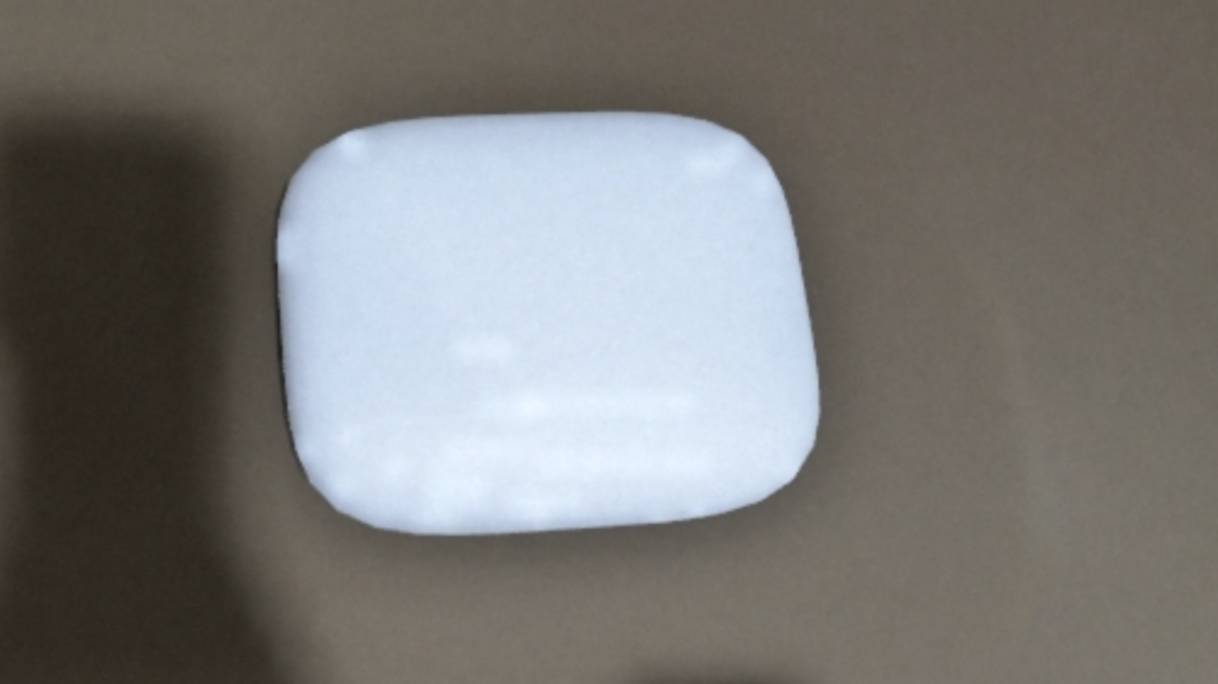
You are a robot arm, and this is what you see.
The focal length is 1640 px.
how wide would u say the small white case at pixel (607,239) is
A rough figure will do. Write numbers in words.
Six centimetres.

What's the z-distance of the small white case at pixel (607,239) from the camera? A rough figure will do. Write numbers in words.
Eighteen centimetres.

